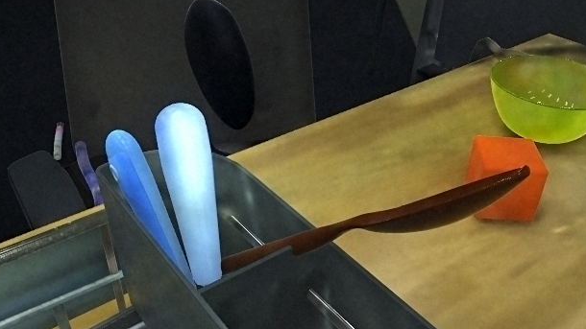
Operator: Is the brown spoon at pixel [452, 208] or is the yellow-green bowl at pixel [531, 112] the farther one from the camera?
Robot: The yellow-green bowl
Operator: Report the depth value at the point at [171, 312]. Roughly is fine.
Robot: 24 cm
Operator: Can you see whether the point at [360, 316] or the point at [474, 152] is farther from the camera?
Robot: The point at [474, 152]
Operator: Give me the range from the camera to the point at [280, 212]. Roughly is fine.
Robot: 25 cm
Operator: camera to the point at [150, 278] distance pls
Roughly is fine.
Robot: 25 cm
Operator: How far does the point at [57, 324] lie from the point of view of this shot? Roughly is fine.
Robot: 31 cm
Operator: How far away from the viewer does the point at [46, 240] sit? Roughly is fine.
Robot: 27 cm
